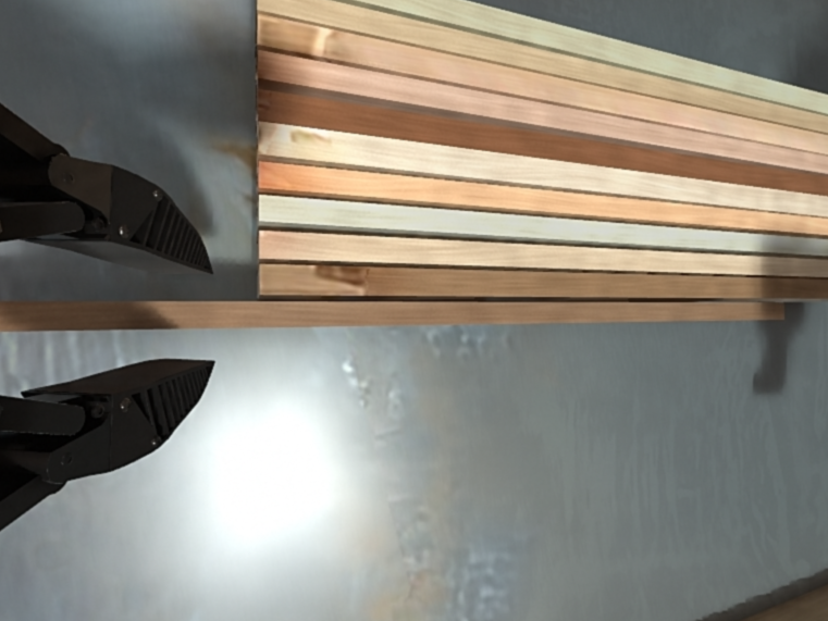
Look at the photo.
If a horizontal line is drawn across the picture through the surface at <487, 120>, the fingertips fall below it.
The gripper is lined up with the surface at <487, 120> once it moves 14.2 cm right and 11.0 cm up.
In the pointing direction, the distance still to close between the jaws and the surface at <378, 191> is 3.3 cm.
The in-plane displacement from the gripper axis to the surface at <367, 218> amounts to 7.7 cm right and 4.9 cm up.
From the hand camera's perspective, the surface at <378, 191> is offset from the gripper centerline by 6.3 cm up.
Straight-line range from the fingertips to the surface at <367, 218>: 9.6 cm.
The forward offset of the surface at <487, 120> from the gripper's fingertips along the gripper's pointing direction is 6.1 cm.
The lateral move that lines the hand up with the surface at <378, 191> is 8.2 cm right.
